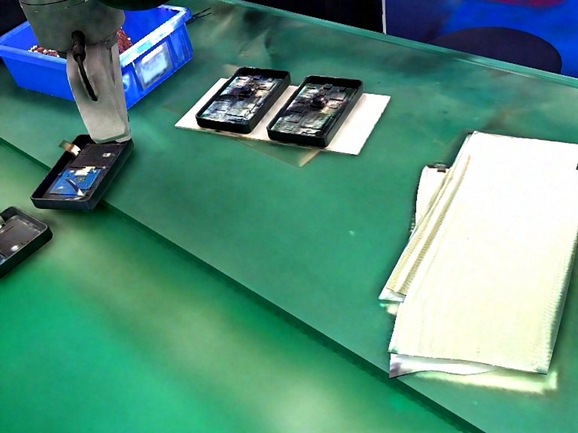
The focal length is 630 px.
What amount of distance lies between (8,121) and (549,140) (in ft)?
2.285

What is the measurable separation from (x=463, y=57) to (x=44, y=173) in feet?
1.808

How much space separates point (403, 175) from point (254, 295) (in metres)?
0.205

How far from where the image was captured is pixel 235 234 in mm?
627

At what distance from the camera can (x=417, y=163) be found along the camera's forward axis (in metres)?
0.663

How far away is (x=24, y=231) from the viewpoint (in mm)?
692

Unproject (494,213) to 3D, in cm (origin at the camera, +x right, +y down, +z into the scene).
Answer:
(19.1, -0.3, 58.0)

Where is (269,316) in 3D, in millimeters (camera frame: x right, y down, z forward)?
(-18, 89, 560)

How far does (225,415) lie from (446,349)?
180mm

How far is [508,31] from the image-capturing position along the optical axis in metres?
1.394

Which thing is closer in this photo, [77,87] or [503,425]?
[503,425]

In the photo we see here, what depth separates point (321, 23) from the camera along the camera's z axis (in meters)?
0.936

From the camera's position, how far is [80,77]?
21.42 inches

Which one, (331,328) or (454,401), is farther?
(331,328)

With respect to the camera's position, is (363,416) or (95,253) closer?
(363,416)

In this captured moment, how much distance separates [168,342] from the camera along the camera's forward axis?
21.88 inches

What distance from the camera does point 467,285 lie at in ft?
1.719
